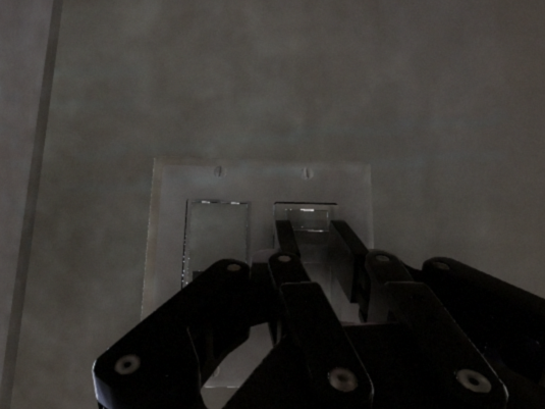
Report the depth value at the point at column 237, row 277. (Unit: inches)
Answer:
4.4 inches
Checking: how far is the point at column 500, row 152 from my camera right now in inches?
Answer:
8.0 inches
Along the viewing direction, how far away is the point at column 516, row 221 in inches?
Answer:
7.8 inches
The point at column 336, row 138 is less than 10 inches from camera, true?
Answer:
yes
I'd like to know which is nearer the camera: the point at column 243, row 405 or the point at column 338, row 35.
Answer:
the point at column 243, row 405
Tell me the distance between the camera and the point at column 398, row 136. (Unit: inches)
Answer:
7.8 inches
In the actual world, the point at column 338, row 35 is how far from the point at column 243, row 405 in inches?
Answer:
7.9 inches
